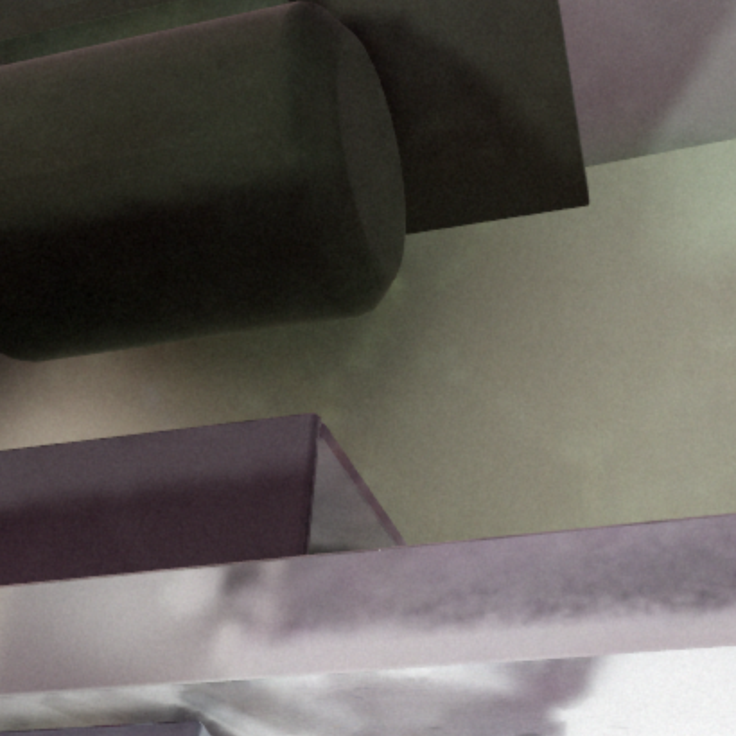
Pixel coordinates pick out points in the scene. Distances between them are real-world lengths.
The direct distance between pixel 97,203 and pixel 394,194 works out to 134 mm.
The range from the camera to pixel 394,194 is 446 mm.
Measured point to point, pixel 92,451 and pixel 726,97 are 521 mm apart.
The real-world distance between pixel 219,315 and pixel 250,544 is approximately 265 mm.
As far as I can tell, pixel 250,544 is 155 mm from the camera.
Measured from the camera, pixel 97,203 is 384 mm away.
